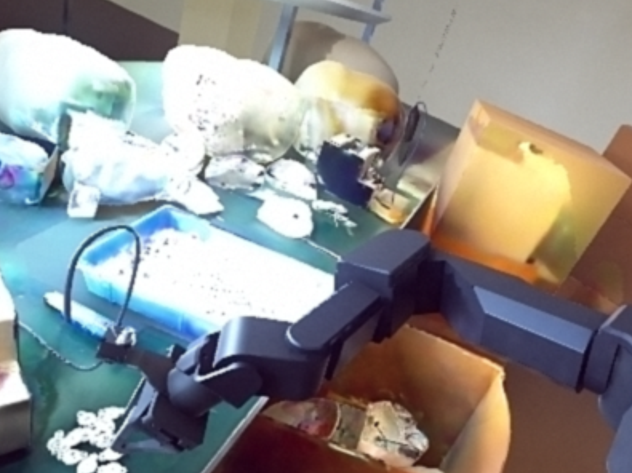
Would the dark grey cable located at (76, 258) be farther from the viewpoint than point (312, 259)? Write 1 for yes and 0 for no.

0

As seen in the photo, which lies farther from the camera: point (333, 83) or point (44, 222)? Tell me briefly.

Point (333, 83) is deeper.

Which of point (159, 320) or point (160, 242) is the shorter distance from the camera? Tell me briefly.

Should be point (159, 320).

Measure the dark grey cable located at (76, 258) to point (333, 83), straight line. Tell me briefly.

Looks like 122.4 centimetres.

